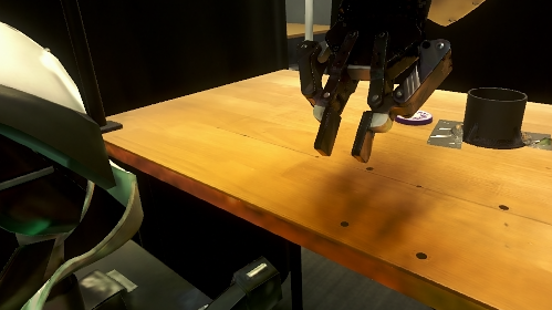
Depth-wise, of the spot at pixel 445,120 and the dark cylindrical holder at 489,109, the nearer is the dark cylindrical holder at 489,109.
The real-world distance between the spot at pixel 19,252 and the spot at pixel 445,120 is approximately sixty-two centimetres.
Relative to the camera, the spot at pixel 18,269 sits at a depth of twenty-three centimetres.
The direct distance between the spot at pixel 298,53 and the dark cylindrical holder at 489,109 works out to thirty-four centimetres.
